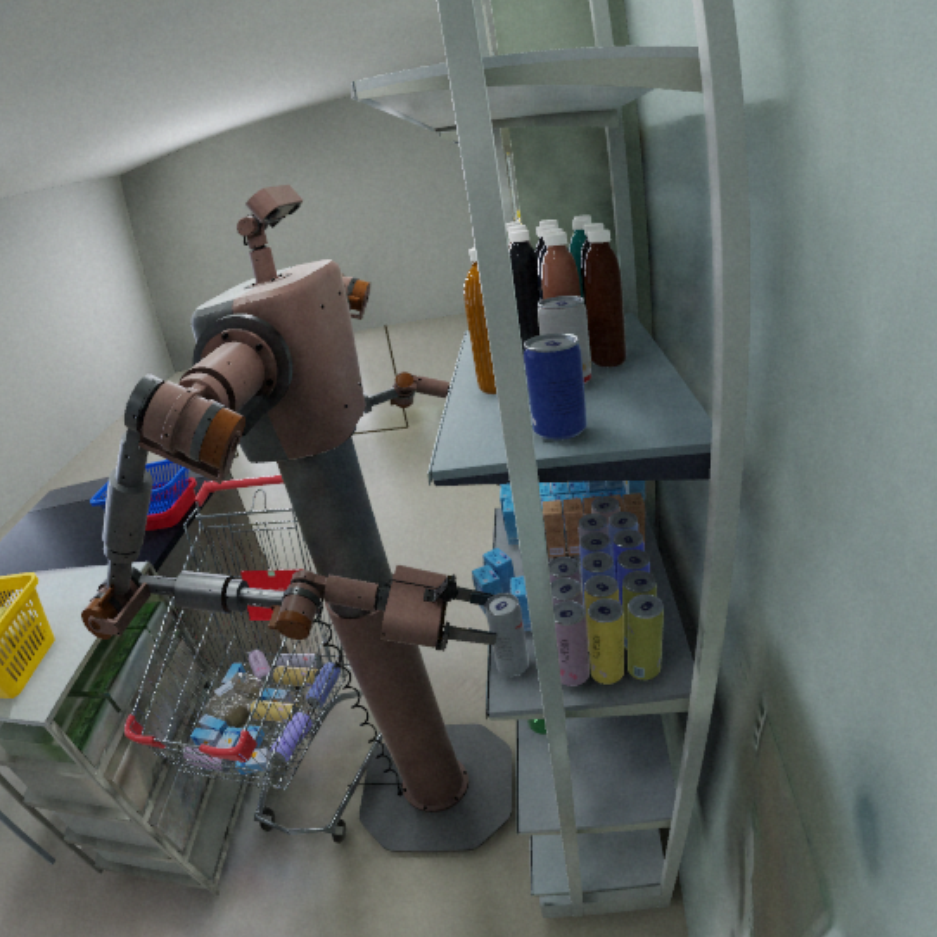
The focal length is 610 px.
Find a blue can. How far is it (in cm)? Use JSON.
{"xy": [545, 355], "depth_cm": 63.9}
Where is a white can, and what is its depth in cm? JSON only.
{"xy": [510, 635], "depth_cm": 92.6}
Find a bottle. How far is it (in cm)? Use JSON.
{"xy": [605, 263], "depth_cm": 79.4}
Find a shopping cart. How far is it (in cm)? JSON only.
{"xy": [268, 822], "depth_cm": 163.1}
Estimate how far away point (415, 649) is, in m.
1.43
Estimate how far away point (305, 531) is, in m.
1.17
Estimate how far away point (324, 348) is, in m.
0.93
